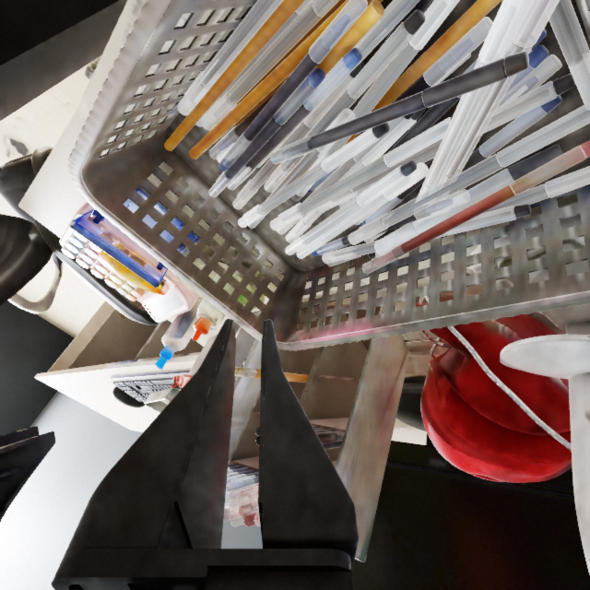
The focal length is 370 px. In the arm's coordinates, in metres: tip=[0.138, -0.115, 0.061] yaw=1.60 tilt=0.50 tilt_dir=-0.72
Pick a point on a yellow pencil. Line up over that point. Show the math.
Yellow pencil: at (263, 32)
Where the gripper would land: (338, 155)
Offset right in the picture ≈ -0.048 m
Offset up in the picture ≈ 0.052 m
Picture right, in the arm's axes = (cos(yaw), sin(yaw)) = (cos(1.60), sin(1.60)) = (-0.029, 1.000)
Picture up, in the arm's axes = (-sin(yaw), cos(yaw)) = (-1.000, -0.029)
Move = offset right × picture right + offset up × picture up = -0.048 × (-0.029, 1.000) + 0.052 × (-1.000, -0.029) = (-0.051, -0.050) m
Goal = tip + move = (0.138, -0.115) + (-0.051, -0.050) = (0.087, -0.165) m
Length of the move = √((-0.051)² + (-0.050)²) = 0.071 m
Already lined up (within 0.02 m)? 0.071 ≥ 0.02, so no
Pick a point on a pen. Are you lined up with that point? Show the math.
Pen: at (555, 163)
Where the gripper would land: (338, 155)
Offset right in the picture ≈ 0.108 m
Offset up in the picture ≈ 0.014 m (measured in the arm's xy plane; from this camera angle, the point appears below the landing spot)
Picture right, in the arm's axes = (cos(yaw), sin(yaw)) = (cos(1.60), sin(1.60)) = (-0.029, 1.000)
Picture up, in the arm's axes = (-sin(yaw), cos(yaw)) = (-1.000, -0.029)
Move = offset right × picture right + offset up × picture up = 0.108 × (-0.029, 1.000) + 0.014 × (-1.000, -0.029) = (-0.017, 0.108) m
Goal = tip + move = (0.138, -0.115) + (-0.017, 0.108) = (0.121, -0.007) m
Length of the move = √((-0.017)² + 0.108²) = 0.109 m
Lined up (within 0.02 m)? 0.109 ≥ 0.02, so no
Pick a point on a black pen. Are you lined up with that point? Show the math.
Black pen: at (310, 144)
Where the gripper would land: (338, 155)
Offset right in the picture ≈ -0.017 m
Offset up in the picture ≈ 0.004 m
Picture right, in the arm's axes = (cos(yaw), sin(yaw)) = (cos(1.60), sin(1.60)) = (-0.029, 1.000)
Picture up, in the arm's axes = (-sin(yaw), cos(yaw)) = (-1.000, -0.029)
Move = offset right × picture right + offset up × picture up = -0.017 × (-0.029, 1.000) + 0.004 × (-1.000, -0.029) = (-0.004, -0.017) m
Goal = tip + move = (0.138, -0.115) + (-0.004, -0.017) = (0.134, -0.132) m
Length of the move = √((-0.004)² + (-0.017)²) = 0.017 m
Lined up (within 0.02 m)? 0.017 < 0.02, so yes
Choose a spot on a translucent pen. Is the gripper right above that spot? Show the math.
Translucent pen: at (244, 222)
Where the gripper would land: (338, 155)
Offset right in the picture ≈ -0.072 m
Offset up in the picture ≈ -0.081 m
Picture right, in the arm's axes = (cos(yaw), sin(yaw)) = (cos(1.60), sin(1.60)) = (-0.029, 1.000)
Picture up, in the arm's axes = (-sin(yaw), cos(yaw)) = (-1.000, -0.029)
Move = offset right × picture right + offset up × picture up = -0.072 × (-0.029, 1.000) + (-0.081) × (-1.000, -0.029) = (0.083, -0.070) m
Goal = tip + move = (0.138, -0.115) + (0.083, -0.070) = (0.221, -0.185) m
Length of the move = √(0.083² + (-0.070)²) = 0.109 m
Lined up (within 0.02 m)? 0.109 ≥ 0.02, so no
